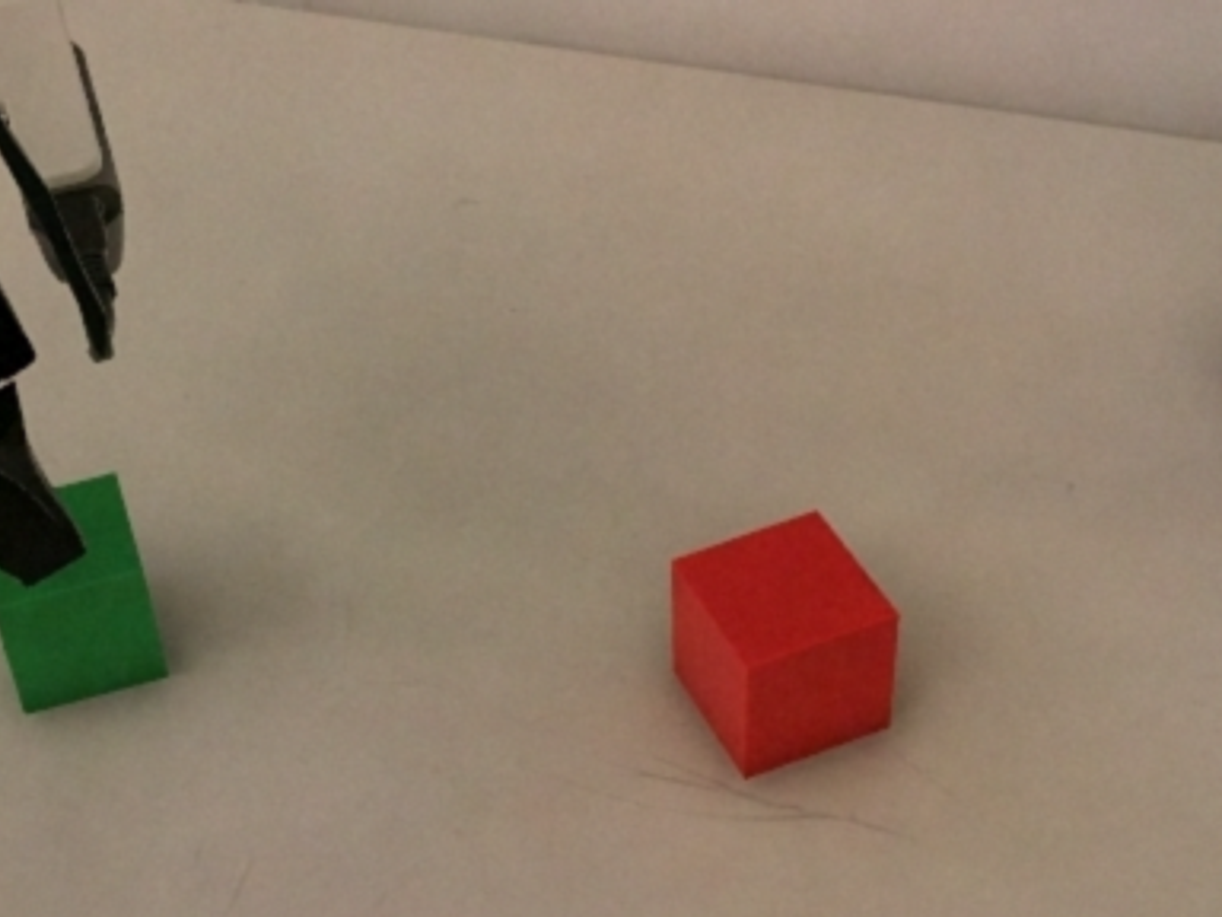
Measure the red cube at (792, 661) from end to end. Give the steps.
True span ≈ 7.0 cm
Opposite edges: (746, 535), (825, 751)
Apparent span = sqrt((825 - 746)^2 + (751 - 535)^2) = 230 px
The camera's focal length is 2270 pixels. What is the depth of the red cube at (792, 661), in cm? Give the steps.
Depth = focal length * true span / apparent span = 2270 * 7.0 / 230 = 69.1 cm
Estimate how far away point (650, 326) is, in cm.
85.2
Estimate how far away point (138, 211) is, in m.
0.946
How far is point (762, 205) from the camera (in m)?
0.896
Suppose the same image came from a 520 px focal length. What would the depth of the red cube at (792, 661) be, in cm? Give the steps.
Depth = focal length * true span / apparent span = 520 * 7.0 / 230 = 15.8 cm
